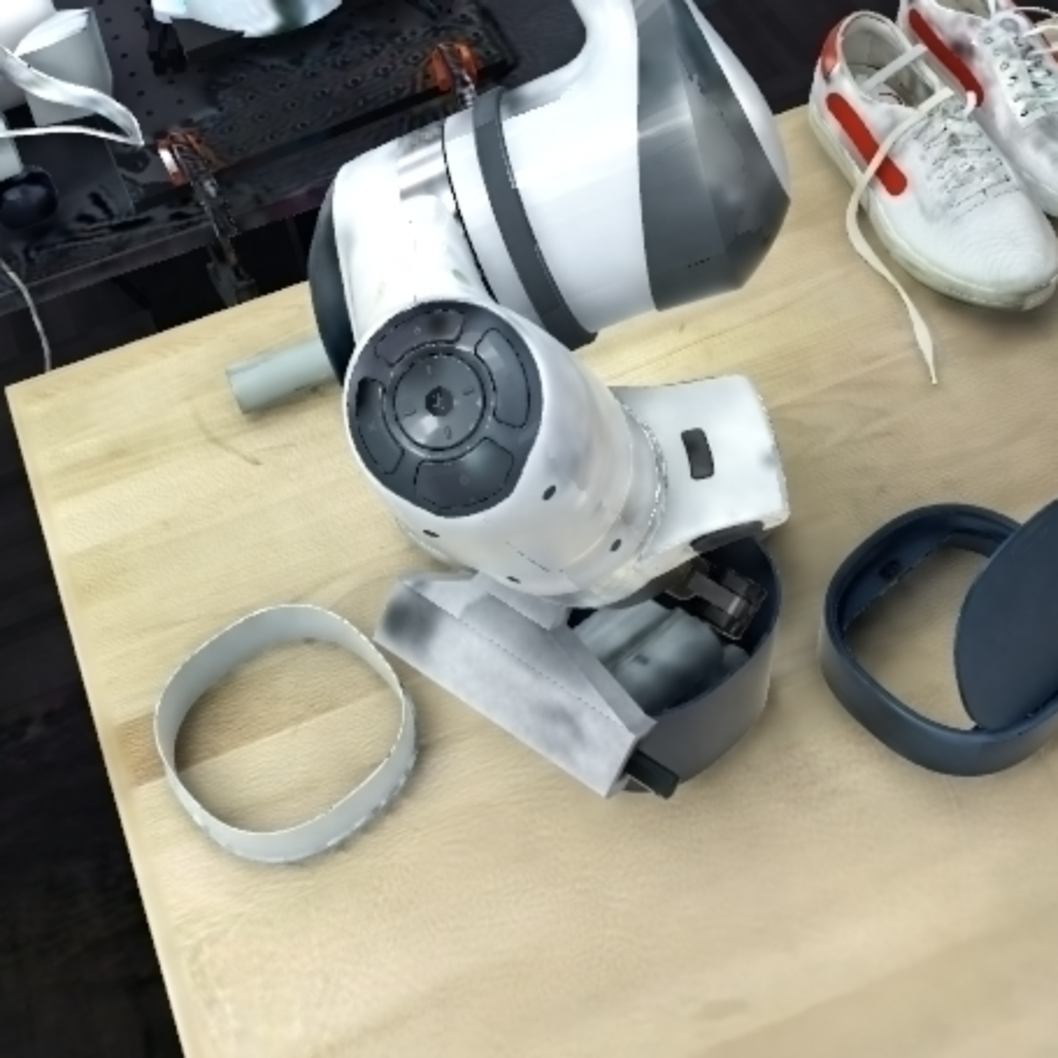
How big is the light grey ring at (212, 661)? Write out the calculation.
Physical span ≈ 13.5 cm
Edge pixels: (186, 808), (385, 658)
Apparent span = √((385 - 186)² + (808 - 658)²) = 249 px
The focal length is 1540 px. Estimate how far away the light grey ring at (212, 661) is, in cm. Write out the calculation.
Distance = focal length · physical span / apparent span = 1540 · 13.5 / 249 = 83.5 cm
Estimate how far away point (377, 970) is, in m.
0.785
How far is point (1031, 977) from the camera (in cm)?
74.8
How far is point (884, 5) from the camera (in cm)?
241.1
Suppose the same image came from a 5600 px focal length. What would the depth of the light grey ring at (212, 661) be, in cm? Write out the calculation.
Distance = focal length · physical span / apparent span = 5600 · 13.5 / 249 = 303.6 cm
